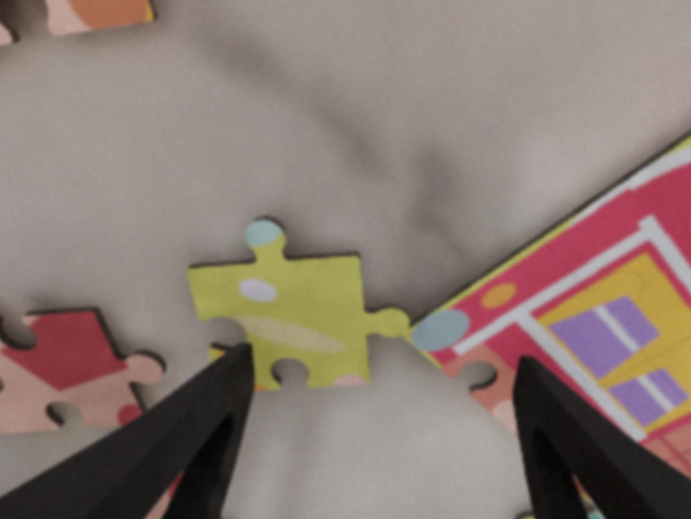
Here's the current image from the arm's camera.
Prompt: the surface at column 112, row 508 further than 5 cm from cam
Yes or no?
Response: yes

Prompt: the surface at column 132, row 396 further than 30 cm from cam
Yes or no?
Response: no

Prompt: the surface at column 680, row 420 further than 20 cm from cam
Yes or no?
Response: no

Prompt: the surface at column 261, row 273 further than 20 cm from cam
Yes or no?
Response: no

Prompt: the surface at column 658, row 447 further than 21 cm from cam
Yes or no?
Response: no

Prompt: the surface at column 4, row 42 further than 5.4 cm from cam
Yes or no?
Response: yes

